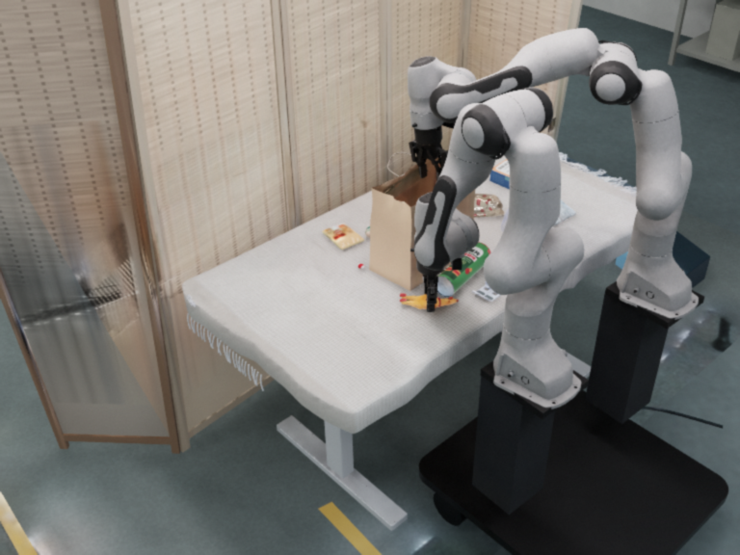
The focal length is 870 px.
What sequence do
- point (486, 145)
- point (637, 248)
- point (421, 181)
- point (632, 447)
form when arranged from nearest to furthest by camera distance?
point (486, 145), point (637, 248), point (421, 181), point (632, 447)

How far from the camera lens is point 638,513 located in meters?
2.537

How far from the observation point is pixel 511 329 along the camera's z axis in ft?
6.773

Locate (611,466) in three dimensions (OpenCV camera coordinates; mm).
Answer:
(740, 581, 2676)

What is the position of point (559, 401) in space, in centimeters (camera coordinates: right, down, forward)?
(45.1, 29.5, 207.9)

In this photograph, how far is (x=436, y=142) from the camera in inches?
92.23

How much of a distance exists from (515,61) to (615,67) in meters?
0.241

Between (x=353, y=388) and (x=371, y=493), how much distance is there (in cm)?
73.0

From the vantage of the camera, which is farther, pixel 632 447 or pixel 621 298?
pixel 632 447

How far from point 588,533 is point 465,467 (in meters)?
0.408

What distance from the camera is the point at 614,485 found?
2619 mm

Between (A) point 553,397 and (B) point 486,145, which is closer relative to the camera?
(B) point 486,145

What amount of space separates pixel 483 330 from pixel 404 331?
21.5 cm

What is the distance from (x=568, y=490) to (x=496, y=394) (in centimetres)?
60.1

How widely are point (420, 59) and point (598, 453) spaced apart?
4.388 feet

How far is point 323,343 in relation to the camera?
2291 millimetres

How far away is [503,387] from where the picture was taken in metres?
2.124

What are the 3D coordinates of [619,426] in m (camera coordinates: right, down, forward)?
(0.802, 0.479, 2.809)

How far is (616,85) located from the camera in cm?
203.3

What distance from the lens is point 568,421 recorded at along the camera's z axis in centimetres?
282.9

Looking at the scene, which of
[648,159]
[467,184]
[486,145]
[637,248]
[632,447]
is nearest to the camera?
[486,145]

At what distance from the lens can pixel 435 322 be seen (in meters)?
2.353

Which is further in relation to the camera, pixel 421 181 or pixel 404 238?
pixel 421 181
